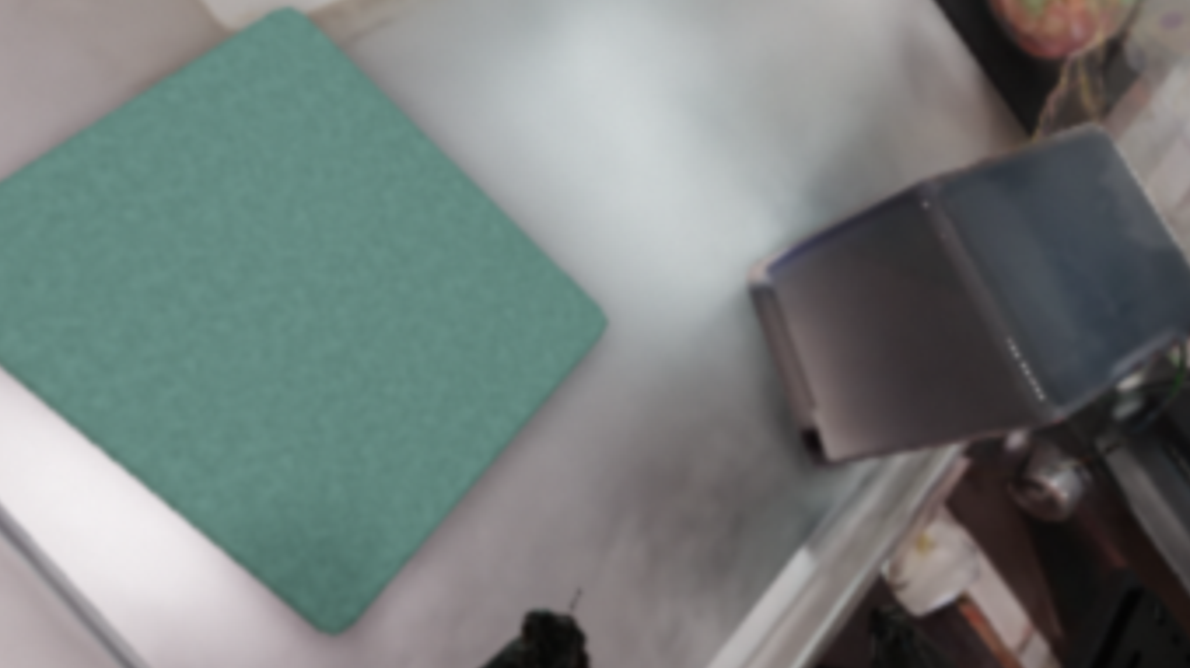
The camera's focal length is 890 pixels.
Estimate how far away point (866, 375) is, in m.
0.38
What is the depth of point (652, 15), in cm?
45.0
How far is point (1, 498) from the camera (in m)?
0.27
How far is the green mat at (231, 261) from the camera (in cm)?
30.7
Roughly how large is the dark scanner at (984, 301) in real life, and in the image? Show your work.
True span: about 18.5 cm
Edge pixels: (777, 376), (1173, 234)
Apparent span = sqrt((1173 - 777)^2 + (376 - 234)^2) = 421 px
